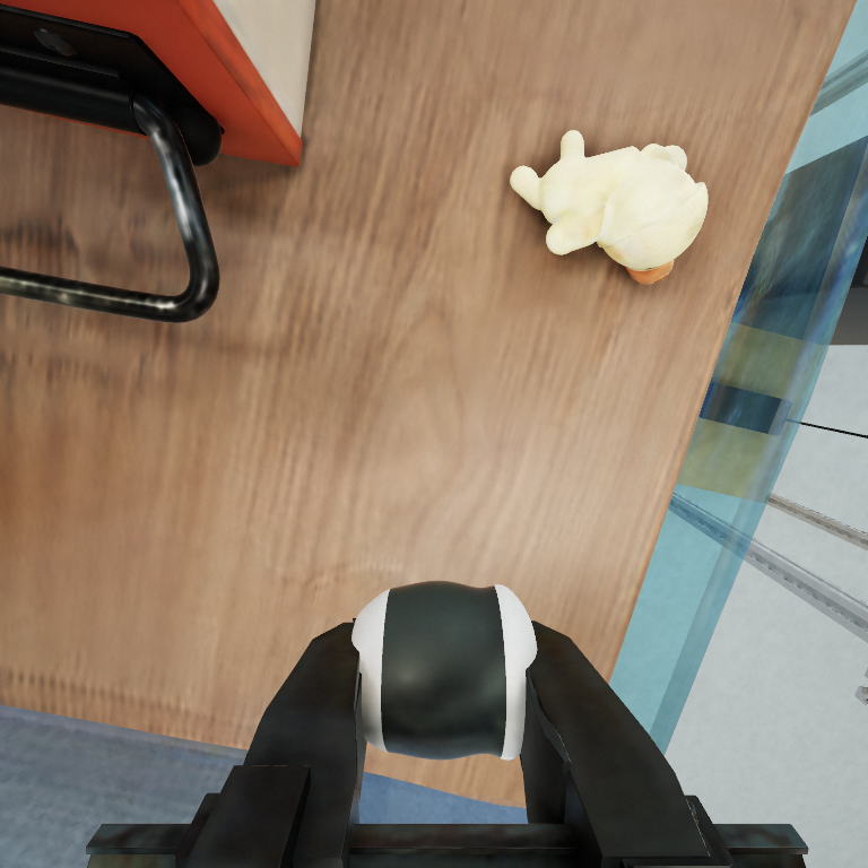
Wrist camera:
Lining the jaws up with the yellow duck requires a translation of 6 cm to the right and 12 cm up.
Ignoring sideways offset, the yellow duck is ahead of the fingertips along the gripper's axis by 7 cm.
